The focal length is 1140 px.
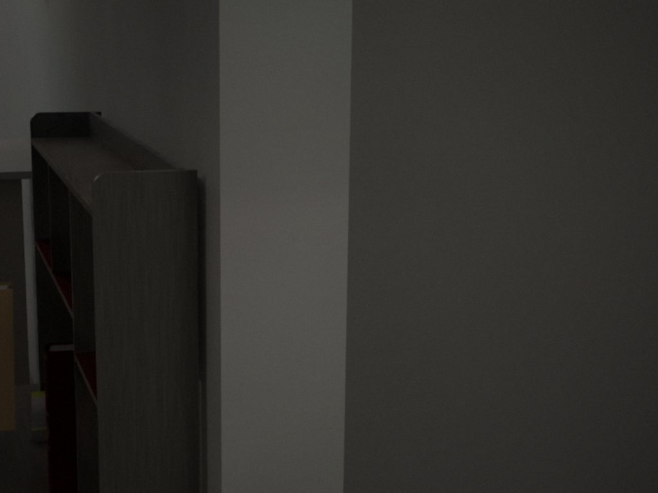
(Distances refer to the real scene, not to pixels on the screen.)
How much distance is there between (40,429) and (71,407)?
353 millimetres

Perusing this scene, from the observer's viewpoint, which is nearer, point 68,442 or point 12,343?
point 12,343

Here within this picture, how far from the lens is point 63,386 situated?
1.89m

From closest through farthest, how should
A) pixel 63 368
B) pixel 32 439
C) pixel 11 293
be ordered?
pixel 11 293 < pixel 63 368 < pixel 32 439

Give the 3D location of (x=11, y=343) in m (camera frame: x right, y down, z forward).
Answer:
(-0.482, 0.147, 1.737)

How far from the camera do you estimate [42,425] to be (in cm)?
224.4

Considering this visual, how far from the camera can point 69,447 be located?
6.286 feet

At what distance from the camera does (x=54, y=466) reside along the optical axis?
6.296 feet

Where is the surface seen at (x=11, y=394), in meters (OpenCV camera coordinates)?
(-0.486, 0.227, 1.754)

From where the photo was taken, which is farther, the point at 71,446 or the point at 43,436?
the point at 43,436

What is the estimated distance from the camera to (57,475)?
1.92 metres

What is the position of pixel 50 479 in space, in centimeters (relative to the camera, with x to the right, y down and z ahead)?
(-46.9, 39.3, 192.5)

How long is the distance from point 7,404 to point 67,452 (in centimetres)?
20.1

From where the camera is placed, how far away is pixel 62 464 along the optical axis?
6.299 feet

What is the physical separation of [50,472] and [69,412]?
112 millimetres

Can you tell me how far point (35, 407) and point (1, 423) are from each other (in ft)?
1.99

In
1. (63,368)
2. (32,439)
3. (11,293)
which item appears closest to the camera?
(11,293)

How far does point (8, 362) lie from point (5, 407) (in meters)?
0.07

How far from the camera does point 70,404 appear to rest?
74.85 inches

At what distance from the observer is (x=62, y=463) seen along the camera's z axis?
1.92m

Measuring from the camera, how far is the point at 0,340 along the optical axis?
1732mm

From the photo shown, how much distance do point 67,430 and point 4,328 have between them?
262 millimetres
